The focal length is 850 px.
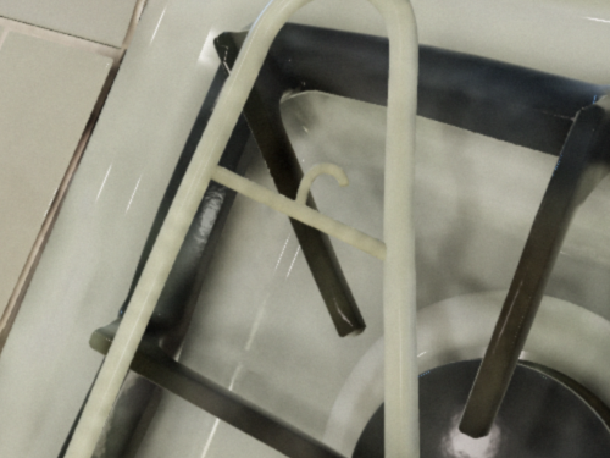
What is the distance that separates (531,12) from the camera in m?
0.24

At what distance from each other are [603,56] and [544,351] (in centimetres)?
8.2

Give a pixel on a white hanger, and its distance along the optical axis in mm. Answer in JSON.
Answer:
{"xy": [123, 345], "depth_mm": 198}

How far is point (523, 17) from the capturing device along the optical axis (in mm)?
246

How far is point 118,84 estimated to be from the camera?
0.31m

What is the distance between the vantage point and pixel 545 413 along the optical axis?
0.727ft

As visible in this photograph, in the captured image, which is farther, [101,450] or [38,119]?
[38,119]

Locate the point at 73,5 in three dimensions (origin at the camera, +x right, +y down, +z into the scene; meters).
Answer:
(-0.091, -0.088, 0.332)

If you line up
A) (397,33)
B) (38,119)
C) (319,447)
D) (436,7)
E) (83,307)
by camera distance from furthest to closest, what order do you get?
(38,119) → (83,307) → (436,7) → (319,447) → (397,33)

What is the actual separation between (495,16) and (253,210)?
0.10 meters

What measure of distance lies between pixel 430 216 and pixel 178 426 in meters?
0.11

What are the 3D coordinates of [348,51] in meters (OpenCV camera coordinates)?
(0.013, -0.054, 0.262)

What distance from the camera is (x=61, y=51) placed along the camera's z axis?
0.33 meters

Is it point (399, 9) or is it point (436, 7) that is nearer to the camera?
point (399, 9)

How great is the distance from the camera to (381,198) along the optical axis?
0.929 feet

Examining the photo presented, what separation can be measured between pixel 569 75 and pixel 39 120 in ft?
0.65

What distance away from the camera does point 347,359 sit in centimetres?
27.5

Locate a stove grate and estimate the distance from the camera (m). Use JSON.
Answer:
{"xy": [593, 116], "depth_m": 0.200}

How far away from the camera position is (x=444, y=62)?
24.6 centimetres
